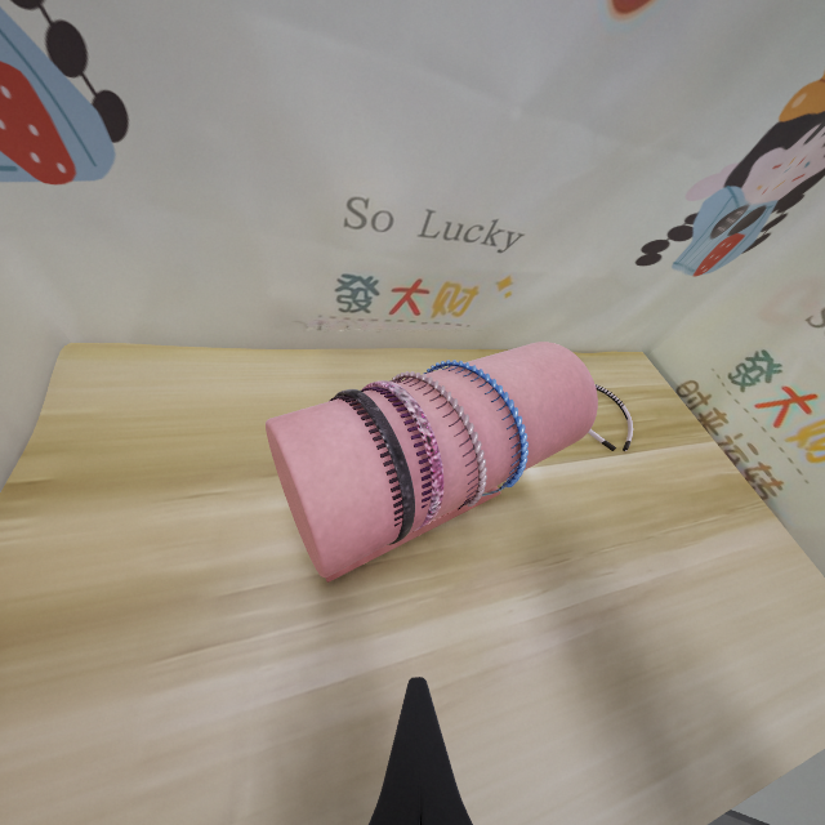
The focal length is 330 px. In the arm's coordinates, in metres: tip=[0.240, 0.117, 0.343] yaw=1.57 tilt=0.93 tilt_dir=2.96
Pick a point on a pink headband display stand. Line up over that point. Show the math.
Pink headband display stand: pixel (346, 511)
Spot straight below the gripper: (348, 663)
Offset right in the picture ≈ -0.025 m
Offset up in the picture ≈ 0.075 m
Picture right, in the arm's axes = (cos(yaw), sin(yaw)) = (cos(1.57), sin(1.57)) = (0.001, 1.000)
Picture up, in the arm's axes = (-sin(yaw), cos(yaw)) = (-1.000, 0.001)
Move = offset right × picture right + offset up × picture up = -0.025 × (0.001, 1.000) + 0.075 × (-1.000, 0.001) = (-0.075, -0.025) m
New position = tip + move = (0.240, 0.117) + (-0.075, -0.025) = (0.165, 0.092) m
Distance to move = √((-0.075)² + (-0.025)²) = 0.079 m
Lined up before moving (within 0.02 m)? 0.079 ≥ 0.02, so no
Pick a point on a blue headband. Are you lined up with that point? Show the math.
Blue headband: pixel (512, 482)
Spot straight below the gripper: (348, 663)
Offset right in the picture ≈ 0.109 m
Offset up in the picture ≈ 0.122 m
Picture right, in the arm's axes = (cos(yaw), sin(yaw)) = (cos(1.57), sin(1.57)) = (0.001, 1.000)
Picture up, in the arm's axes = (-sin(yaw), cos(yaw)) = (-1.000, 0.001)
Move = offset right × picture right + offset up × picture up = 0.109 × (0.001, 1.000) + 0.122 × (-1.000, 0.001) = (-0.122, 0.109) m
New position = tip + move = (0.240, 0.117) + (-0.122, 0.109) = (0.118, 0.226) m
Distance to move = √((-0.122)² + 0.109²) = 0.164 m
Lined up (within 0.02 m)? 0.164 ≥ 0.02, so no
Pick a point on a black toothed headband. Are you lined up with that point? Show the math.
Black toothed headband: pixel (406, 482)
Spot straight below the gripper: (348, 663)
Offset right in the picture ≈ 0.010 m
Offset up in the picture ≈ 0.094 m
Picture right, in the arm's axes = (cos(yaw), sin(yaw)) = (cos(1.57), sin(1.57)) = (0.001, 1.000)
Picture up, in the arm's axes = (-sin(yaw), cos(yaw)) = (-1.000, 0.001)
Move = offset right × picture right + offset up × picture up = 0.010 × (0.001, 1.000) + 0.094 × (-1.000, 0.001) = (-0.094, 0.010) m
New position = tip + move = (0.240, 0.117) + (-0.094, 0.010) = (0.146, 0.127) m
Distance to move = √((-0.094)² + 0.010²) = 0.095 m
Lined up (within 0.02 m)? 0.095 ≥ 0.02, so no
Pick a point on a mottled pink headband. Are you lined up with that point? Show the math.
Mottled pink headband: pixel (424, 435)
Spot straight below the gripper: (348, 663)
Offset right in the picture ≈ 0.019 m
Offset up in the picture ≈ 0.123 m
Picture right, in the arm's axes = (cos(yaw), sin(yaw)) = (cos(1.57), sin(1.57)) = (0.001, 1.000)
Picture up, in the arm's axes = (-sin(yaw), cos(yaw)) = (-1.000, 0.001)
Move = offset right × picture right + offset up × picture up = 0.019 × (0.001, 1.000) + 0.123 × (-1.000, 0.001) = (-0.123, 0.019) m
New position = tip + move = (0.240, 0.117) + (-0.123, 0.019) = (0.117, 0.136) m
Distance to move = √((-0.123)² + 0.019²) = 0.124 m
Lined up (within 0.02 m)? 0.124 ≥ 0.02, so no
